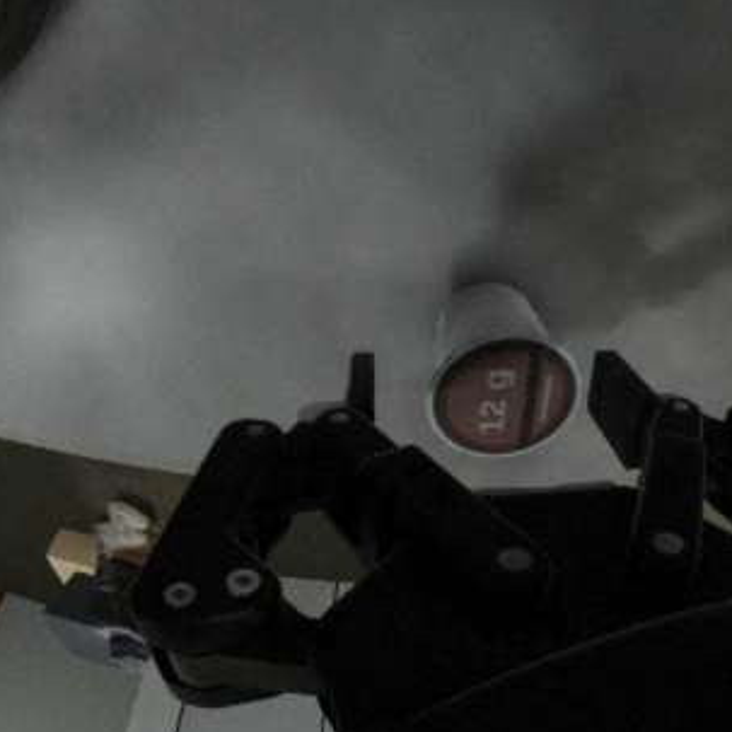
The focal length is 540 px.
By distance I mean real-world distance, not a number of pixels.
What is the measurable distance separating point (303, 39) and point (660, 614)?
0.170 m

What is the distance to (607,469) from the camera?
23.9 centimetres

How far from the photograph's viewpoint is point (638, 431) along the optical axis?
0.130 metres

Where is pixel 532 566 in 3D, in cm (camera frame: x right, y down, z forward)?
(2.4, 3.0, 7.2)

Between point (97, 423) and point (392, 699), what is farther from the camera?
point (97, 423)

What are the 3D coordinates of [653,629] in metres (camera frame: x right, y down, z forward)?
(0.025, 0.024, 0.040)

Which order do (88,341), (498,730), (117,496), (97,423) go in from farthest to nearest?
(117,496) > (97,423) > (88,341) > (498,730)

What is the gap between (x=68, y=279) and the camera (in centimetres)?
19.6

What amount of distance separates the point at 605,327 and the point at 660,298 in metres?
0.025

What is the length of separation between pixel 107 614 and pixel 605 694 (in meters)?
1.754

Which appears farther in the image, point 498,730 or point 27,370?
point 27,370

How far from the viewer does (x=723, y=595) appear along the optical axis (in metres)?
0.068

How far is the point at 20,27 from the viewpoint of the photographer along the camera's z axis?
0.413 ft

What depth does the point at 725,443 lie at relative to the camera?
0.112 metres

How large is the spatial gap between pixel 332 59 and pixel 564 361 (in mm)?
116

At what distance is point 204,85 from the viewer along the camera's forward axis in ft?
0.498

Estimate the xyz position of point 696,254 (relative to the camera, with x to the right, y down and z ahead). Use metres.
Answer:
(0.126, -0.039, 0.175)

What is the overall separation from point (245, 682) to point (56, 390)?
0.205m

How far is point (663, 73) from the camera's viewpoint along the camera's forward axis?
139 millimetres

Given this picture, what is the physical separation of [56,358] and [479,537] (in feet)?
0.703

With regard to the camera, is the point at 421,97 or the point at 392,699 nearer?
the point at 392,699

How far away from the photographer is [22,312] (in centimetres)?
20.7

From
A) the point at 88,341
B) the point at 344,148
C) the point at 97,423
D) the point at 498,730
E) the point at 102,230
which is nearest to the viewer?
the point at 498,730
